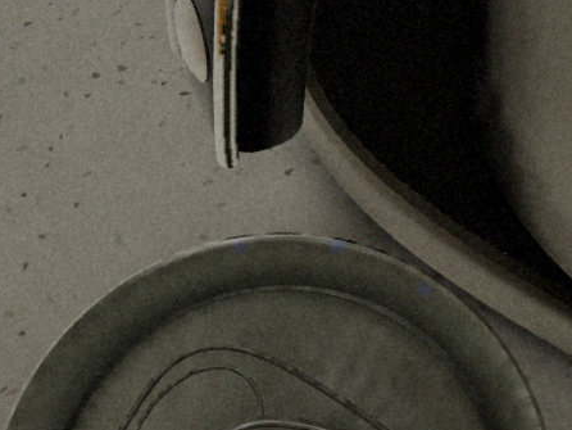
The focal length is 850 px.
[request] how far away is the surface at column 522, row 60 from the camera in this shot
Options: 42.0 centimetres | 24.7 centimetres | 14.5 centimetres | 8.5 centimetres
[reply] 14.5 centimetres
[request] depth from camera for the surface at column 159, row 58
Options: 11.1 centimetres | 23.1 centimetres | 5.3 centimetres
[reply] 23.1 centimetres
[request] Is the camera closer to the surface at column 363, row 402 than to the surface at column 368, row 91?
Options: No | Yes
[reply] Yes
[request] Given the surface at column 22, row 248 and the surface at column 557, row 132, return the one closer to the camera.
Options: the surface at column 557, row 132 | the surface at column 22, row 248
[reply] the surface at column 557, row 132
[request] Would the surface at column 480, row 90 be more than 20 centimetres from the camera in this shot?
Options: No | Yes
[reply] No
